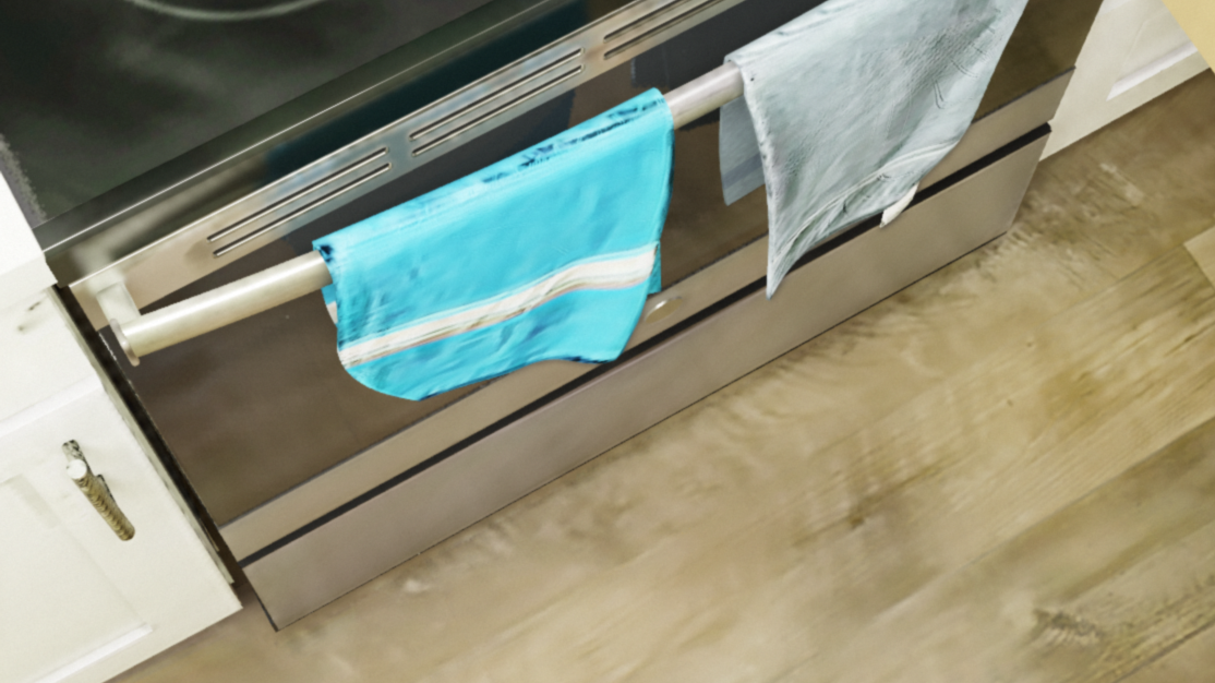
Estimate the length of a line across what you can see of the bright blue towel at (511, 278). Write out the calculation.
Actual size ≈ 20.7 cm
Opposite edges: (339, 356), (668, 208)
Size in pixels = √((668 − 339)² + (356 − 208)²) = 361 px
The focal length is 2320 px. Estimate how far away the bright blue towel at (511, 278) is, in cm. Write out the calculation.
Depth = focal length × actual size / size in pixels = 2320 × 20.7 / 361 = 133.0 cm
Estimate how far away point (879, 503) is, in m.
2.056
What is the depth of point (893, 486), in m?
2.062
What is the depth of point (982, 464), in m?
2.073
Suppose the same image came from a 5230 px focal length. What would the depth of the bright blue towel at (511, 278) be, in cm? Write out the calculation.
Depth = focal length × actual size / size in pixels = 5230 × 20.7 / 361 = 299.9 cm
